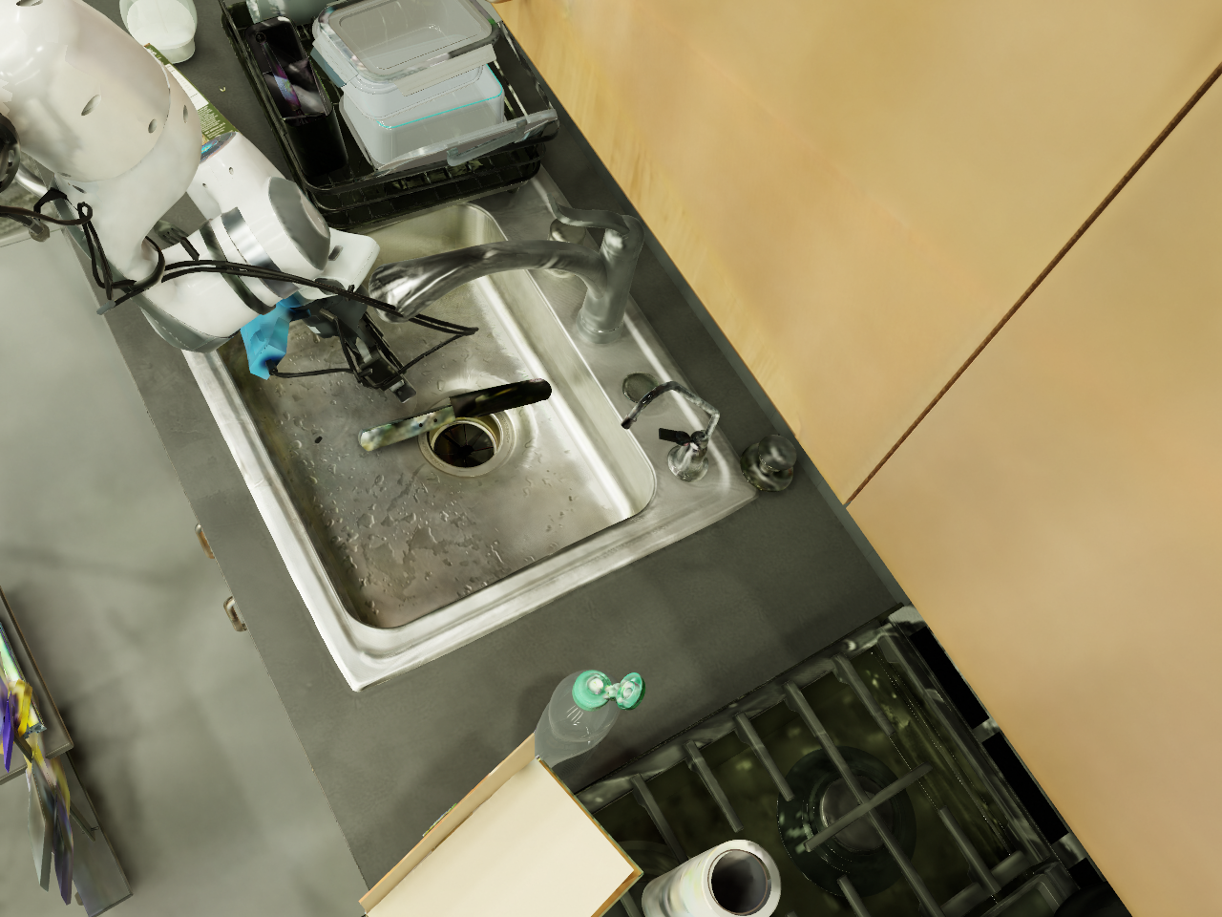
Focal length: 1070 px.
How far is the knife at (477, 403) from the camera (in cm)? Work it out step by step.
Actual size: about 24.3 cm
Edge pixels: (358, 438), (548, 383)
Size in the image = sqrt((548 - 358)^2 + (438 - 383)^2) = 198 px
Depth = focal length * actual size / size in the image = 1070 * 24.3 / 198 = 131.3 cm
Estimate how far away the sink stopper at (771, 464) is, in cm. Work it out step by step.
Actual size: about 6.4 cm
Edge pixels: (746, 479), (796, 450)
Size in the image = sqrt((796 - 746)^2 + (479 - 450)^2) = 58 px
Depth = focal length * actual size / size in the image = 1070 * 6.4 / 58 = 118.1 cm
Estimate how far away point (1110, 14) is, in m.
0.362
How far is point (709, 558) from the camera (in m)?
1.159
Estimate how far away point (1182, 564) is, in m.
0.429
